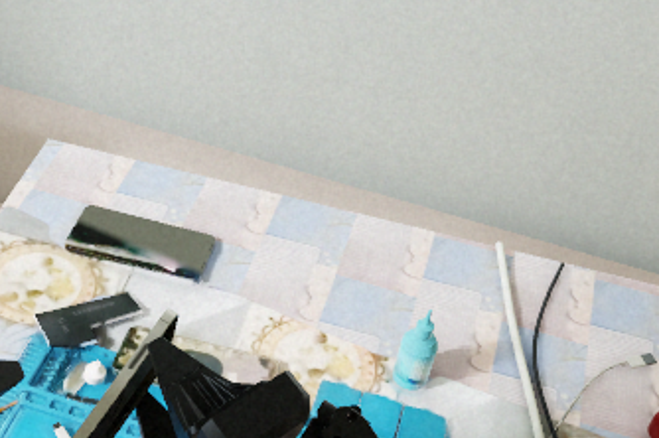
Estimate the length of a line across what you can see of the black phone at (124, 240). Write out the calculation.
Real size ≈ 15.1 cm
Opposite edges: (73, 227), (208, 262)
Apparent size = √((208 − 73)² + (262 − 227)²) = 139 px
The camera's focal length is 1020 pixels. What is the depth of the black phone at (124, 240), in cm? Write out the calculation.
Distance from the camera = focal length × real size / apparent size = 1020 × 15.1 / 139 = 110.8 cm
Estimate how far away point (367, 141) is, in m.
2.281
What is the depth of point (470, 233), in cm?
230.3
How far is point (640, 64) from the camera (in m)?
1.951
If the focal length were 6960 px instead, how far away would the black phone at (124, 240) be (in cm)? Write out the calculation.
Distance from the camera = focal length × real size / apparent size = 6960 × 15.1 / 139 = 756.1 cm
